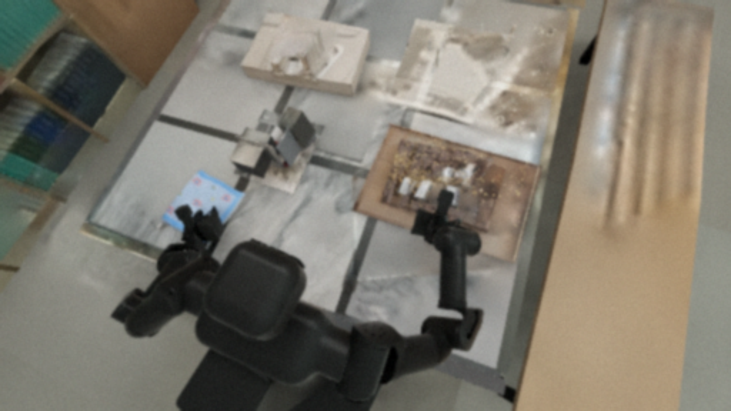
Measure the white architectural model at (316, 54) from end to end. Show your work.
Real size ≈ 56.1 cm
Endpoints: (251, 42), (363, 63)
Size in the image = √((363 − 251)² + (63 − 42)²) = 114 px
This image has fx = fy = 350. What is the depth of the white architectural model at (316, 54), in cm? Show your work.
Distance = focal length × real size ÷ size in the image = 350 × 56.1 ÷ 114 = 172.2 cm
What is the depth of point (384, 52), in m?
1.685
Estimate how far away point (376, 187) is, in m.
1.431
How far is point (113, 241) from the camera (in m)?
1.478
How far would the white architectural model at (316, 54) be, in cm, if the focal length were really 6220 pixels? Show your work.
Distance = focal length × real size ÷ size in the image = 6220 × 56.1 ÷ 114 = 3060.9 cm
